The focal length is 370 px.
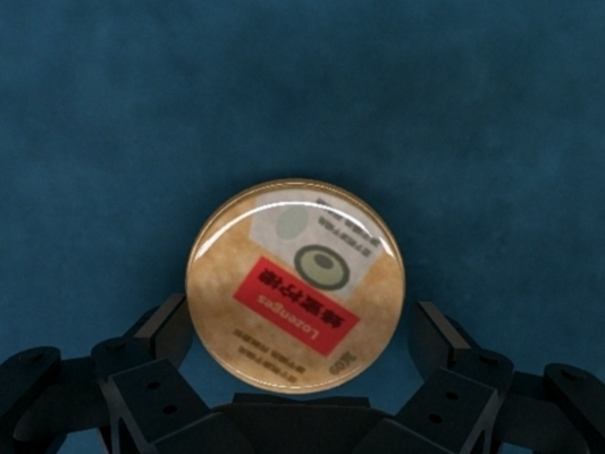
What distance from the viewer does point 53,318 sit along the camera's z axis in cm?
15.8

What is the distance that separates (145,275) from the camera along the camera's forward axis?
154mm

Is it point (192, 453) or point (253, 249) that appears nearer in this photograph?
point (192, 453)

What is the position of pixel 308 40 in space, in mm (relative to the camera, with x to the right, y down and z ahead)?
(2, -70, 136)

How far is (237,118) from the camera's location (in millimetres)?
142

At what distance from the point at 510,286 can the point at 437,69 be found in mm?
93

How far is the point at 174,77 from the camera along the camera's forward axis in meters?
0.139

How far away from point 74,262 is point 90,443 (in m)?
0.085

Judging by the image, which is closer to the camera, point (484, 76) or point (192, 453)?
point (192, 453)

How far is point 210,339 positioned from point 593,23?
0.598ft

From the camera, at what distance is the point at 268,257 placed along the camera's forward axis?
0.126m

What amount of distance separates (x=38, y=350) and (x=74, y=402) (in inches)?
0.64

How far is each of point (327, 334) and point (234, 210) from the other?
5.4cm

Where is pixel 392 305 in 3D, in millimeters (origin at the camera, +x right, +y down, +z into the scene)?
(31, 27, 129)

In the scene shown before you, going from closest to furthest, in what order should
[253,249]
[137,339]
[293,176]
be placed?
[137,339], [253,249], [293,176]

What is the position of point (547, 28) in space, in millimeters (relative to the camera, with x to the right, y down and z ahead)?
(91, -74, 136)

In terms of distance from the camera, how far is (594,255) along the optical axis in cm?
15.3

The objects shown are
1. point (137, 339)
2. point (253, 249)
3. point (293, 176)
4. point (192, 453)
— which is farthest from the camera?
point (293, 176)

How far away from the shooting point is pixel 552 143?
0.473 ft

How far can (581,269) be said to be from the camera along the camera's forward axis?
0.154 m

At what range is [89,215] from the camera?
0.490ft

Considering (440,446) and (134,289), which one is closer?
(440,446)

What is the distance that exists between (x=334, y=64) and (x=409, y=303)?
0.334 feet
